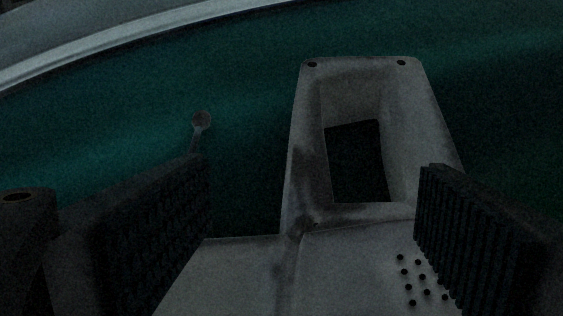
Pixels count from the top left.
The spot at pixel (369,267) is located 4 centimetres from the end effector's fingertips.
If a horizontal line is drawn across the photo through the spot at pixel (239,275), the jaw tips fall above it.
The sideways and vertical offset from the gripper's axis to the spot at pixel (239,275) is 3 centimetres to the left and 3 centimetres down.
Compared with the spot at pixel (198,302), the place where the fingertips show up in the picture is higher.
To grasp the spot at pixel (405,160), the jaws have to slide right.
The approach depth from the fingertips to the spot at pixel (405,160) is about 7 centimetres.
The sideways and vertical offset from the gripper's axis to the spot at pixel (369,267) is 2 centimetres to the right and 3 centimetres down.
